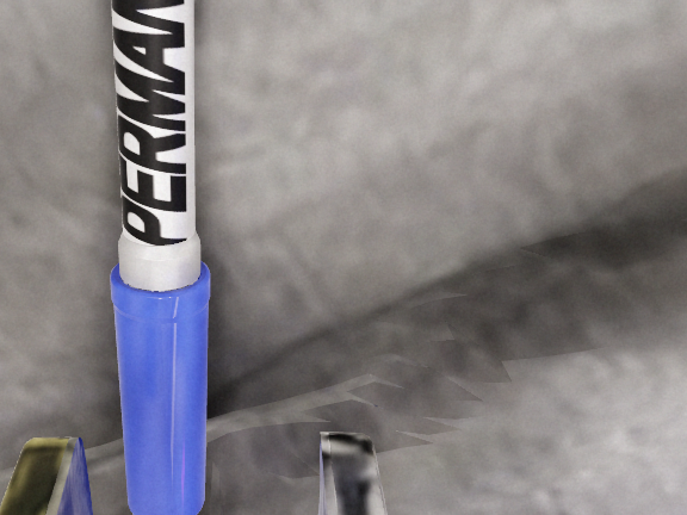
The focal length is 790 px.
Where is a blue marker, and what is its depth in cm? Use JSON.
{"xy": [167, 82], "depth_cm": 10.4}
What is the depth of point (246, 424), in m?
0.150
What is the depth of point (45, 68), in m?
0.112
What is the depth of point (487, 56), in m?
0.118
